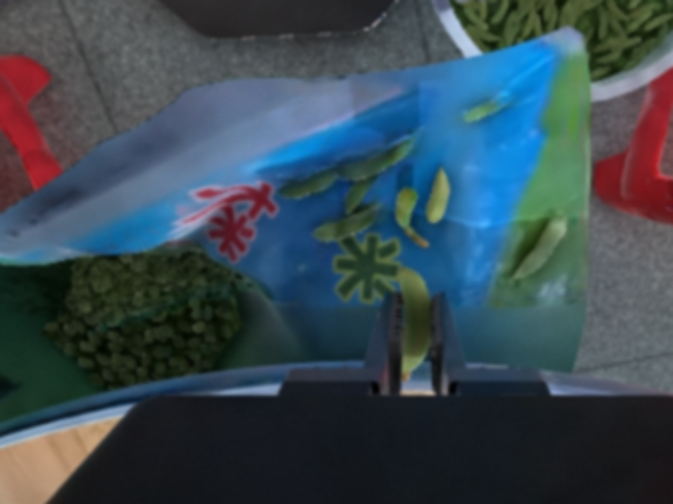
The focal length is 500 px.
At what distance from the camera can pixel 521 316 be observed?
0.334 m

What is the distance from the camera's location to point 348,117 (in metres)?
0.289

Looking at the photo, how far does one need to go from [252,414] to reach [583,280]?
0.291 meters

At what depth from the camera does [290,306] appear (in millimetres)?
378

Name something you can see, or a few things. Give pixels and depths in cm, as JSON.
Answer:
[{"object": "bean pod", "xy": [418, 340], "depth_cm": 19.7}]

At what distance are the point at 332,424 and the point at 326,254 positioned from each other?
0.238 meters

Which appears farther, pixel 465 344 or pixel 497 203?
pixel 465 344

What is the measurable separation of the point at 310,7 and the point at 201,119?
630 millimetres

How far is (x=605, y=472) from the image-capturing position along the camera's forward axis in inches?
3.56

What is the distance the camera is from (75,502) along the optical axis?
10.1 cm

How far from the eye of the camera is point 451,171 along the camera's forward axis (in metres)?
0.294

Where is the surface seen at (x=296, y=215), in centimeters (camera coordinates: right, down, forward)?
(-2.4, -2.5, 35.3)

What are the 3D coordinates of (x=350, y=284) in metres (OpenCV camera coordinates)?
(0.013, 0.022, 0.349)

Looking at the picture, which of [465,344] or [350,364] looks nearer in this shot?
[350,364]

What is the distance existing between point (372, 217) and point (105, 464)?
0.773ft

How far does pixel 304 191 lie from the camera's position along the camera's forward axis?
1.046ft

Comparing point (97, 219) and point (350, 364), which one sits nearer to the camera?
point (350, 364)

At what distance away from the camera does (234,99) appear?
0.289 m
